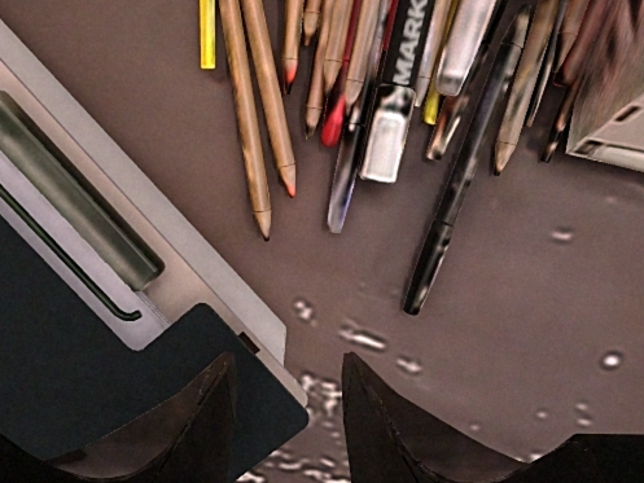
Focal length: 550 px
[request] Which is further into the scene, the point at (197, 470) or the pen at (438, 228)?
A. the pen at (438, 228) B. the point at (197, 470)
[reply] A. the pen at (438, 228)
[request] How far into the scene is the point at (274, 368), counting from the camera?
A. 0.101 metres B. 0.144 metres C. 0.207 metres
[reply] C. 0.207 metres
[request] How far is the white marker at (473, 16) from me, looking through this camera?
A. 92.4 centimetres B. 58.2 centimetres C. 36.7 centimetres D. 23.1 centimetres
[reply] D. 23.1 centimetres
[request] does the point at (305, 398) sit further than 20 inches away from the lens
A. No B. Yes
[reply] A. No
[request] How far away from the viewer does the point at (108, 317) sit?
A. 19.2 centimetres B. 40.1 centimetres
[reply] A. 19.2 centimetres
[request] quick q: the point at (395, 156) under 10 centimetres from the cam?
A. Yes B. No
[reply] B. No
